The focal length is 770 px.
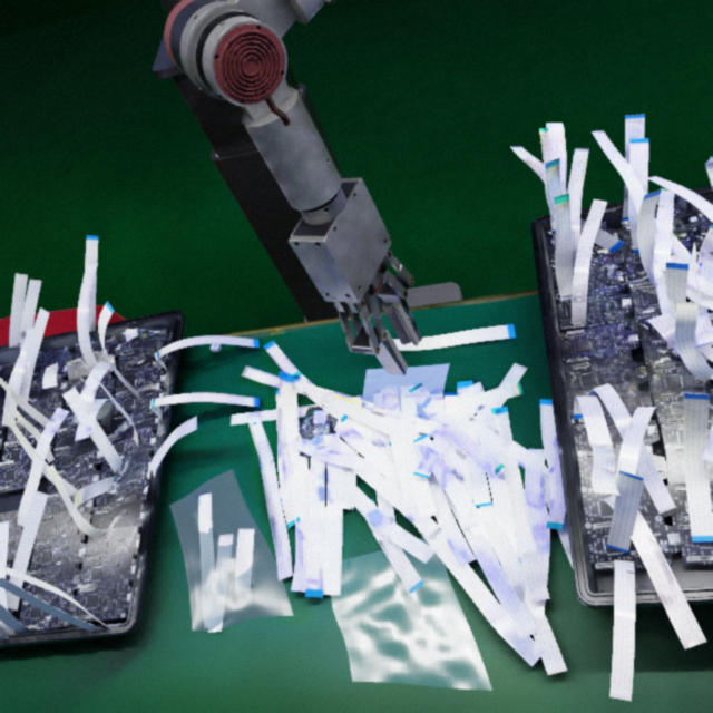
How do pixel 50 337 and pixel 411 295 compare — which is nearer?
pixel 50 337

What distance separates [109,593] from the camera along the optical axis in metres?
0.824

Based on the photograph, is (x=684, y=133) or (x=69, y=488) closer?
(x=69, y=488)

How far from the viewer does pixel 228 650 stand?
2.522ft

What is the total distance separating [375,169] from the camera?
2378 millimetres

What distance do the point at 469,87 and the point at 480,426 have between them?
190.3 cm

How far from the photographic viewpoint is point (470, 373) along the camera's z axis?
86.2 cm

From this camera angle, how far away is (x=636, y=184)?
73.9cm

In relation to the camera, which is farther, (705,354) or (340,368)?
(340,368)

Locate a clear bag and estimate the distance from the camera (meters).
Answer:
[242, 553], 0.814 meters

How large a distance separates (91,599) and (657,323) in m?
0.639

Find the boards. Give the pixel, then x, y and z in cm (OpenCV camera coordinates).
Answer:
(630,475), at (19.2, 8.3, 54.4)

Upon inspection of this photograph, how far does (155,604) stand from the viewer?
32.31 inches

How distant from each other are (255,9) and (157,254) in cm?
194.3

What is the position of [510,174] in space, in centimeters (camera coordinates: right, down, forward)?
(43.8, -51.7, 219.8)

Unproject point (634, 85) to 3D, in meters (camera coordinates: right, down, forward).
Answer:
(0.806, -0.787, 2.247)

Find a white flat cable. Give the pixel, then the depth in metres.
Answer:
(358, 416), 0.861 metres

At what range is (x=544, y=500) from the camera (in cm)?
75.1

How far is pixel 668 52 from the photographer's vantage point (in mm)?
2278

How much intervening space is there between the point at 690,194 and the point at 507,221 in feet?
4.619
